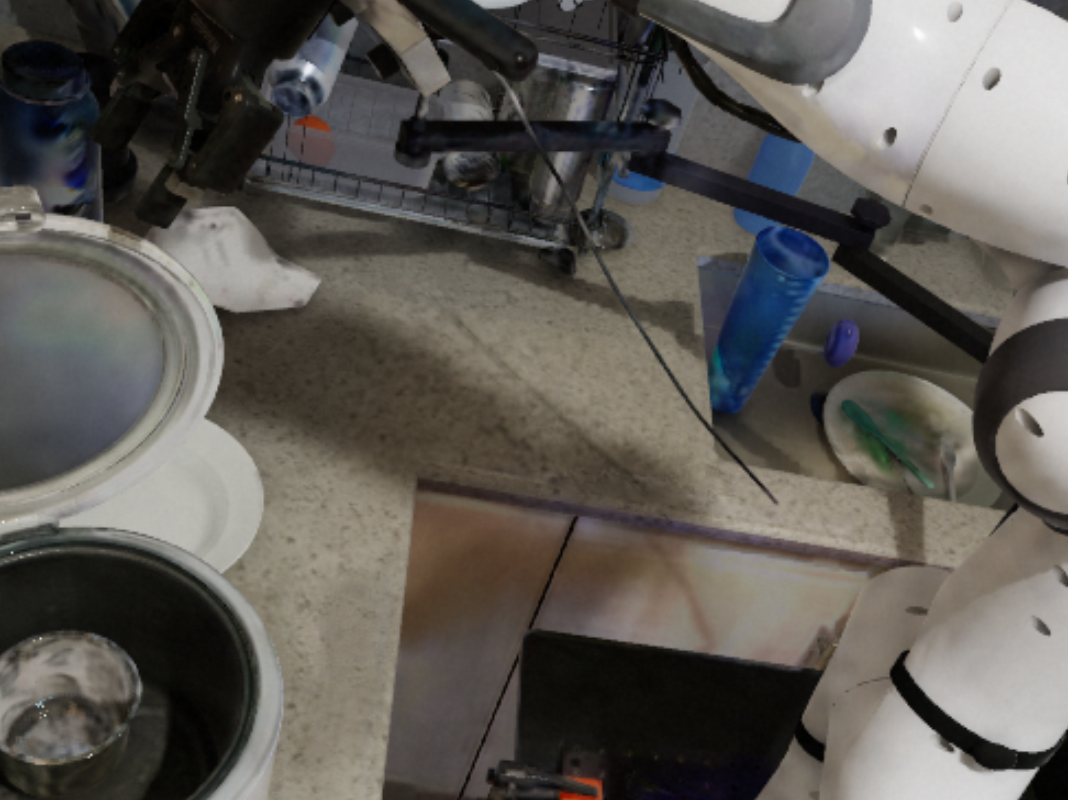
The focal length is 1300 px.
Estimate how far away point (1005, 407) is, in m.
0.599
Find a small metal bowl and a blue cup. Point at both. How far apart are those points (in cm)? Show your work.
Small metal bowl: pixel (56, 700), depth ~ 97.5 cm
Blue cup: pixel (790, 271), depth ~ 160.4 cm
Offset across the image ~ 76.4 cm
Depth offset = 160.4 - 97.5 = 62.9 cm
Distance = sqrt(offset across the image**2 + depth offset**2) = sqrt(76.4**2 + 62.9**2) = 99.0 cm
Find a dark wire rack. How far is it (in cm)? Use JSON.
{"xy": [440, 201], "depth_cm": 156.5}
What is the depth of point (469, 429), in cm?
138.4
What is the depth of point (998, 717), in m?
0.759
